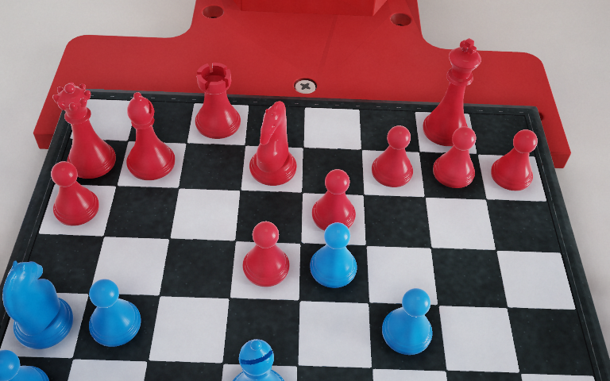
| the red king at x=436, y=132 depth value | 25.3 cm |
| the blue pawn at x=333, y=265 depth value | 20.9 cm |
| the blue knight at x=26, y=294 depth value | 18.3 cm |
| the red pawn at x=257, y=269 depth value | 21.0 cm |
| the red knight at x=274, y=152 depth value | 23.0 cm |
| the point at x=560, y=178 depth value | 26.9 cm |
